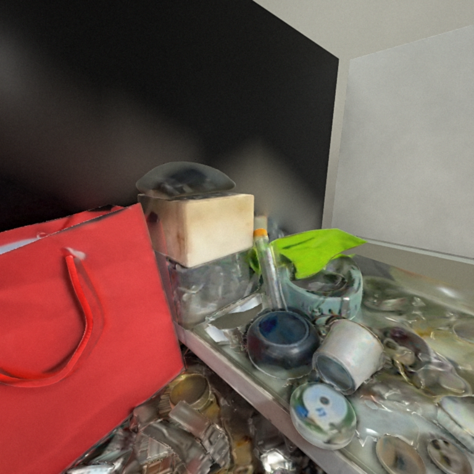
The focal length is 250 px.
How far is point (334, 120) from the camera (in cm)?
86.4
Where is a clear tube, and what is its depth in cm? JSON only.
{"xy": [267, 272], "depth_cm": 22.5}
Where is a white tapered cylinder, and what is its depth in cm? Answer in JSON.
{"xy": [355, 359], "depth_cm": 14.5}
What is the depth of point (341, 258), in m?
0.273
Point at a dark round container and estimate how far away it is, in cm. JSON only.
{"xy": [268, 342], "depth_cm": 16.6}
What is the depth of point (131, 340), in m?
0.186
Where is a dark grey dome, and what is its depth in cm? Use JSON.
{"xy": [158, 182], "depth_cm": 19.4}
